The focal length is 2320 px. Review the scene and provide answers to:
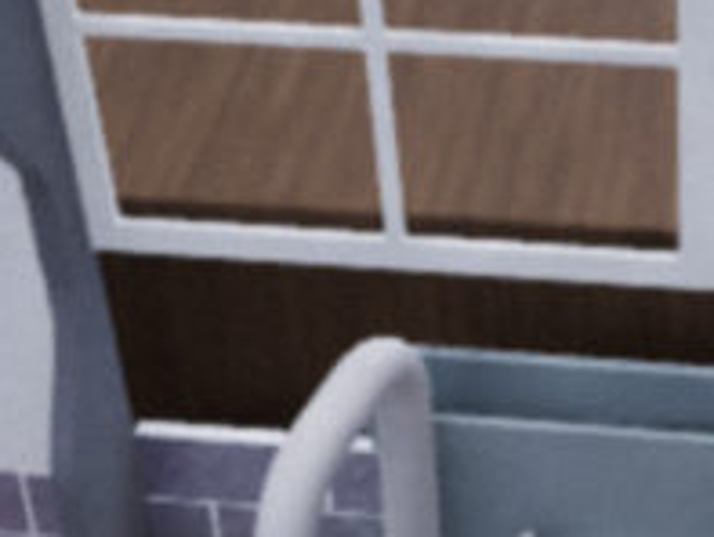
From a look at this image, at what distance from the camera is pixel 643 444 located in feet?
3.532

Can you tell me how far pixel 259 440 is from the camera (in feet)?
3.913

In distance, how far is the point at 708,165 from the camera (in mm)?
1018

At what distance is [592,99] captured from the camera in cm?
130.7

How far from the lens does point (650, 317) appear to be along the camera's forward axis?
1.272m

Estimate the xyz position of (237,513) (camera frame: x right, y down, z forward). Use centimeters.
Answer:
(-6.2, 12.8, 122.9)

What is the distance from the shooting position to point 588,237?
1225 millimetres

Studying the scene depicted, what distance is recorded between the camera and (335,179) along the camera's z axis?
1.271 m

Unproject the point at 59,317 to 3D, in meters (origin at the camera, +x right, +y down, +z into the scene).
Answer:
(-0.140, 0.023, 1.118)

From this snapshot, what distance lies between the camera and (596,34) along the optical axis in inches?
53.42

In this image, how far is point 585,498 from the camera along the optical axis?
1118 mm
